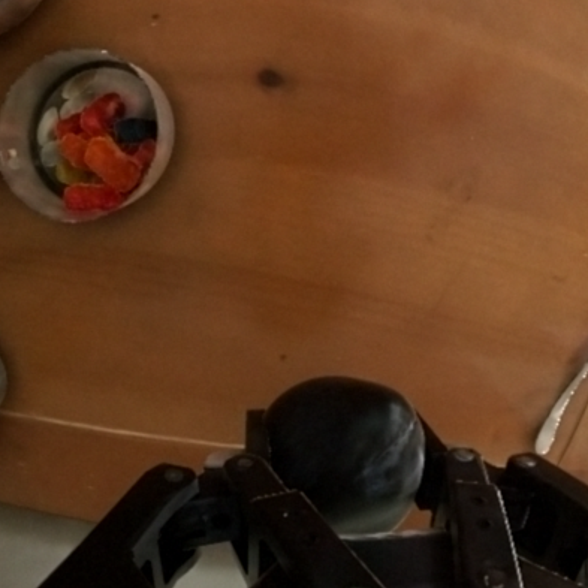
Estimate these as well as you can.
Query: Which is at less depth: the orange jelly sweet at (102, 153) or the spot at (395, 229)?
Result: orange jelly sweet at (102, 153)
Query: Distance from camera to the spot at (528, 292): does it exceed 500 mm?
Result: No
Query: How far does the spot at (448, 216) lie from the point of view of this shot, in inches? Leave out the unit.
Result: 8.4
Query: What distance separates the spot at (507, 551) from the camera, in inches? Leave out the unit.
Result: 2.8
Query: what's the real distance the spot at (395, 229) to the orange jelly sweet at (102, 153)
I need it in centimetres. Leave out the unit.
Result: 13.5
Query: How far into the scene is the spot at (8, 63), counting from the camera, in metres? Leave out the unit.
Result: 0.173
